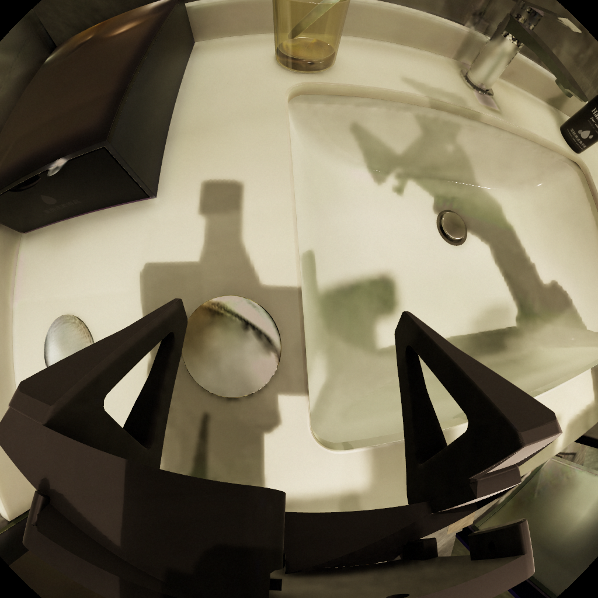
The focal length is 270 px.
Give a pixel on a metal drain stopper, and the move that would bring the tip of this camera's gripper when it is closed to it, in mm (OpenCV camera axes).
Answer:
(452, 221), offset (251, -133, 264)

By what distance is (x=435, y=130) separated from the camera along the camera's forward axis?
29.5 centimetres

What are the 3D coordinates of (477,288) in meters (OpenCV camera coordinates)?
(0.277, -0.017, 0.359)

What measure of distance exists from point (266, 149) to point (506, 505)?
1899mm

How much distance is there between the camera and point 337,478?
168 millimetres

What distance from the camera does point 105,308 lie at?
176 mm

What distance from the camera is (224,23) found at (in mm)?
200

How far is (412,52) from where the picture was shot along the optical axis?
0.235 meters

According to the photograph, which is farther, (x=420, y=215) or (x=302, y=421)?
(x=420, y=215)

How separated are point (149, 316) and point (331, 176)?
31.1cm

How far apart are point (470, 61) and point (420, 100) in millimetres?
181

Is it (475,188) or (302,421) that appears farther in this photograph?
(475,188)

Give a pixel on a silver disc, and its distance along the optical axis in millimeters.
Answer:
[243,355], 175 millimeters

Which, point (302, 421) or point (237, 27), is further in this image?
point (237, 27)

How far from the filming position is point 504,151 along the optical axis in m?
0.309

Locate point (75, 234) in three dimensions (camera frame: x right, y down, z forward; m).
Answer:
(-0.202, -0.058, 0.182)

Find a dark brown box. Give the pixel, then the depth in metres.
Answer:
[111, 114], 0.113 metres

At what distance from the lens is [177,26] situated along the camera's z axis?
15.9 cm

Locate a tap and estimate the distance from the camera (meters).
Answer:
(484, 70), 0.200 meters

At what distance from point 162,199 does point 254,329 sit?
0.423 feet

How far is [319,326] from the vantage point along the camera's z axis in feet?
0.884
